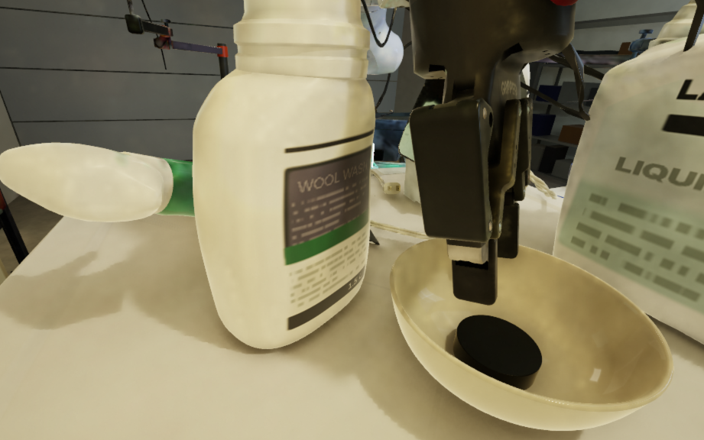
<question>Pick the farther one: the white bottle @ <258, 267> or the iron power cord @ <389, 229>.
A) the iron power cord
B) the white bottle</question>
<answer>A</answer>
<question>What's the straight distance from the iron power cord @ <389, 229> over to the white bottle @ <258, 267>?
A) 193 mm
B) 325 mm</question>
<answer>A</answer>
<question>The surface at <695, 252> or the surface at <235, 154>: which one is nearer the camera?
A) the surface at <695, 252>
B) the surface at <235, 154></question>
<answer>B</answer>
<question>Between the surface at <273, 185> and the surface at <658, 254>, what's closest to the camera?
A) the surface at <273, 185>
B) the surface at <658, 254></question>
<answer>A</answer>
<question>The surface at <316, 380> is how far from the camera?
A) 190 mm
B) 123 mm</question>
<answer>A</answer>
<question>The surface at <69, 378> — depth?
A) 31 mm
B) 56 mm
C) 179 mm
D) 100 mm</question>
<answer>C</answer>
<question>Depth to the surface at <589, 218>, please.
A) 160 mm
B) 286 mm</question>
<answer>B</answer>
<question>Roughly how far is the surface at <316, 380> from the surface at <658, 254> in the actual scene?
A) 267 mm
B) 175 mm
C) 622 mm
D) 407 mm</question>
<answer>A</answer>
